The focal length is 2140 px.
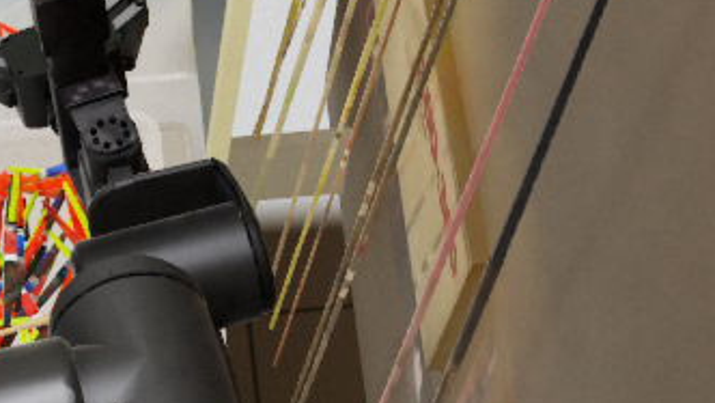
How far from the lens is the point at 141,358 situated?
3.549ft

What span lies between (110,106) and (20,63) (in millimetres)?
94

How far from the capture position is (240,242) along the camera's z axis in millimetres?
1364

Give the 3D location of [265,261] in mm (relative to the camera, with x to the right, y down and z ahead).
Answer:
(-58, 38, 1367)

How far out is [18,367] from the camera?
1070 millimetres

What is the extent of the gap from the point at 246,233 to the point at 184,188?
7.1 cm

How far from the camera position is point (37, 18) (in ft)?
4.517

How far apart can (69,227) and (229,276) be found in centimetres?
37.8

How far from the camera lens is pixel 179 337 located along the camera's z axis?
1.099 metres

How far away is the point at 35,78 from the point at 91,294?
0.378 m

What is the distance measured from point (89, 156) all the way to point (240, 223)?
11.2 cm

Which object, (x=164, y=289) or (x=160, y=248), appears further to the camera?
(x=160, y=248)

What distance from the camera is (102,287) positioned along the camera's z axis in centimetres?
112.4

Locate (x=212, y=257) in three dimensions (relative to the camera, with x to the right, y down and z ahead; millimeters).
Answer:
(-92, 35, 1359)

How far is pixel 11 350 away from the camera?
3.565ft

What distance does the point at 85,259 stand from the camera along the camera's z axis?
1.355m

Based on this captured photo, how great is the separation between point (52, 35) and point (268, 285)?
0.215 metres

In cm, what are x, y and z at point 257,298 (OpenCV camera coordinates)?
(-6.4, 6.2, 137.2)

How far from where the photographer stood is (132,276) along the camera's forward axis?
1.127 meters
